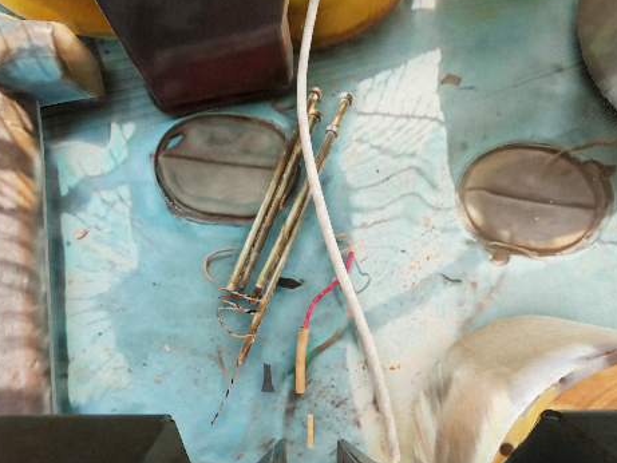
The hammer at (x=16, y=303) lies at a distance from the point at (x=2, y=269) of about 1.6cm.
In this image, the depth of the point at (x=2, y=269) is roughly 10.6cm.
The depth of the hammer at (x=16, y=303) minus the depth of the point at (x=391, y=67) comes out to -4.2cm.
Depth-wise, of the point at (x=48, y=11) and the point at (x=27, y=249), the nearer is the point at (x=27, y=249).
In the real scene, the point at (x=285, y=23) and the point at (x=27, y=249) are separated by 15.7cm, point to point.
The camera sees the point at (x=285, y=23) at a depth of 12.8cm.
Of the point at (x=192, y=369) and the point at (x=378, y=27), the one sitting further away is the point at (x=378, y=27).
